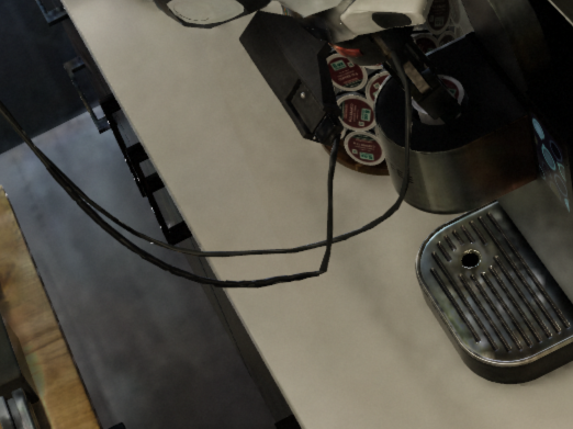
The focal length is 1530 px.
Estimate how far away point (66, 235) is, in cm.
301.5
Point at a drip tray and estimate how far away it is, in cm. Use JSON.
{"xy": [534, 370], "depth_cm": 153.6}
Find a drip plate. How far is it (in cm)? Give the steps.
Pixel: (493, 315)
Edge pixels: (447, 327), (541, 260)
Apparent size = √((541 - 447)² + (327 - 260)²) = 115 px
Real size ≈ 12.3 cm
Depth = focal length × real size / apparent size = 1530 × 12.3 / 115 = 163.6 cm
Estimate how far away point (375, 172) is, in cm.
177.3
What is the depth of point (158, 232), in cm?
296.1
